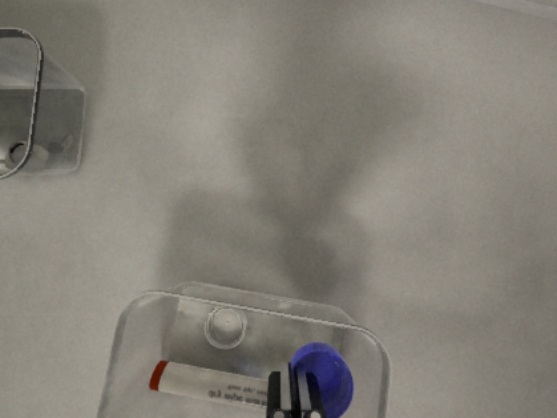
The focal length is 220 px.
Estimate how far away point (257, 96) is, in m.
0.208
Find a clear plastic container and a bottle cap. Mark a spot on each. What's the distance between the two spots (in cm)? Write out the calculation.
Clear plastic container: at (55, 108), depth ≈ 17.3 cm
Bottle cap: at (231, 324), depth ≈ 18.5 cm
Difference across the image ≈ 22.0 cm
Depth difference = 18.5 - 17.3 = 1.2 cm
Distance = sqrt(difference across the image^2 + depth difference^2) = sqrt(22.0^2 + 1.2^2) = 22.0 cm
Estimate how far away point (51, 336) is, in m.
0.191
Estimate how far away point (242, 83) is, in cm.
21.0
